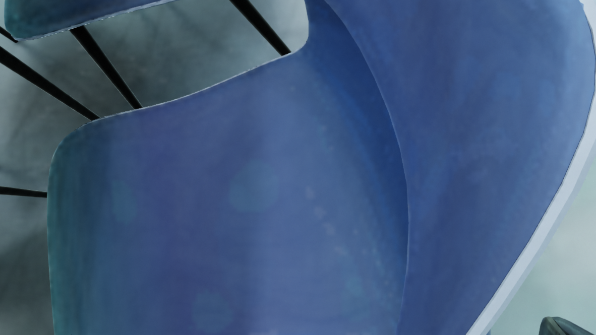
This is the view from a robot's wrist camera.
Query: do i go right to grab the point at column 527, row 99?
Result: Yep
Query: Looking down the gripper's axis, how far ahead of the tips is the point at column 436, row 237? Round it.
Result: 16cm
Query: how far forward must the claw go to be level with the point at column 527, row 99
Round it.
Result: 11cm
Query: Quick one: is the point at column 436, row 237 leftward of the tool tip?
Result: Nope
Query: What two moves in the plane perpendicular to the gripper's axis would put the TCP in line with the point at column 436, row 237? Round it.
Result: 7cm to the right / 8cm down
